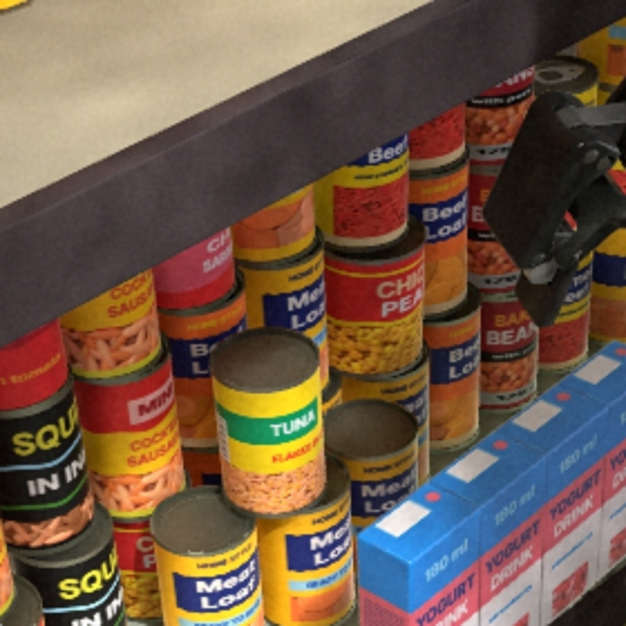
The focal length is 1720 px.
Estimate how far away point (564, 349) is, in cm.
106.5
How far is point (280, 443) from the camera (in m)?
0.82
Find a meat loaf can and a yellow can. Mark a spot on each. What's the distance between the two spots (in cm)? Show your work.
Meat loaf can: at (229, 582), depth ≈ 84.3 cm
Yellow can: at (255, 443), depth ≈ 81.7 cm
Gap in the image plane ≈ 6.9 cm
Depth gap = 84.3 - 81.7 = 2.6 cm
Total distance = √(gap in the image plane² + depth gap²) = √(6.9² + 2.6²) = 7.4 cm
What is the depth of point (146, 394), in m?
0.82
